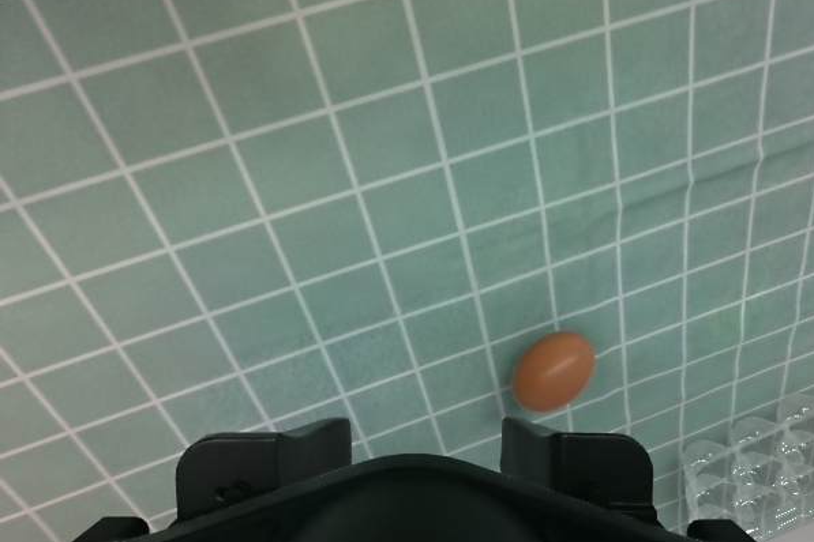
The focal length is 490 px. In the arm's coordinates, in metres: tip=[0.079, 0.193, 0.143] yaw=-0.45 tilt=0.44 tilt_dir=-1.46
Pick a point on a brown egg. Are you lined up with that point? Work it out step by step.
Brown egg: pixel (555, 364)
Where the gripper would land: (382, 313)
Error right in the picture ≈ 0.095 m
Error up in the picture ≈ -0.027 m
Picture right, in the arm's axes = (cos(yaw), sin(yaw)) = (cos(-0.45), sin(-0.45)) = (0.900, -0.435)
Picture up, in the arm's axes = (-sin(yaw), cos(yaw)) = (0.435, 0.900)
Move = error right · picture right + error up · picture up = 0.095 · (0.900, -0.435) + (-0.027) · (0.435, 0.900) = (0.074, -0.066) m
Goal = tip + move = (0.079, 0.193) + (0.074, -0.066) = (0.153, 0.127) m
Distance to move = √(0.074² + (-0.066)²) = 0.099 m
Lined up (within 0.02 m)? 0.099 ≥ 0.02, so no
